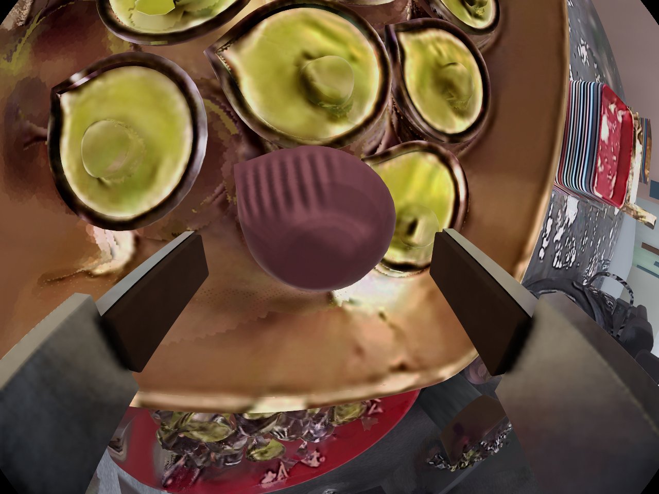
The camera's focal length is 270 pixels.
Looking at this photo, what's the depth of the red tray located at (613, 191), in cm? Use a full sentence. In this image, the depth of the red tray located at (613, 191) is roughly 67.2 cm.
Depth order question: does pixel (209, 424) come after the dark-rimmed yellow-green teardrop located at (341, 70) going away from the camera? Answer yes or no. yes
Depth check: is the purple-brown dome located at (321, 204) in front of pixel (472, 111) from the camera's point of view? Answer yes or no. yes
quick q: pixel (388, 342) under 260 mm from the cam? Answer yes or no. yes
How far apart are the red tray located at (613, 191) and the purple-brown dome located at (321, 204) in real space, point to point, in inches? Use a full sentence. Measured point to point, the red tray located at (613, 191) and the purple-brown dome located at (321, 204) are 52.3 in apart.
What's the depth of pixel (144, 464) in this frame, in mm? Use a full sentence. The depth of pixel (144, 464) is 220 mm.
